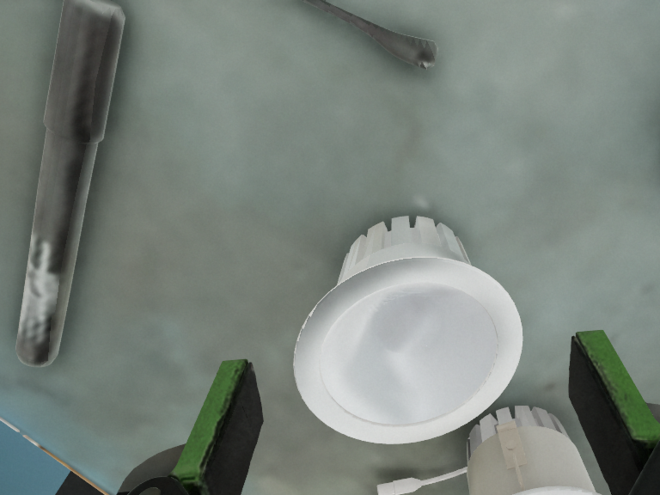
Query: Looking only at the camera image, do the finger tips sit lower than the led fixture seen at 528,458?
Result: no
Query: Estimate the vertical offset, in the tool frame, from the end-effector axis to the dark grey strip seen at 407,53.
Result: 8.0 cm up
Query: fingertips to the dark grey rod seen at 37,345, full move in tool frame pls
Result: 14.5 cm to the left, 2.7 cm down and 3.9 cm forward
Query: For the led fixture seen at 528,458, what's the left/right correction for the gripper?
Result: 4.8 cm to the right
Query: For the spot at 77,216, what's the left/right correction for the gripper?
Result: 11.6 cm to the left
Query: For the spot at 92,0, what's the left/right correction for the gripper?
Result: 9.1 cm to the left
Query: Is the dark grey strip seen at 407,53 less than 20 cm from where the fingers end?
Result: yes
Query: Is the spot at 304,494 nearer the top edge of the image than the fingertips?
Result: no
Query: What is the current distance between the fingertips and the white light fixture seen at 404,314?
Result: 1.2 cm
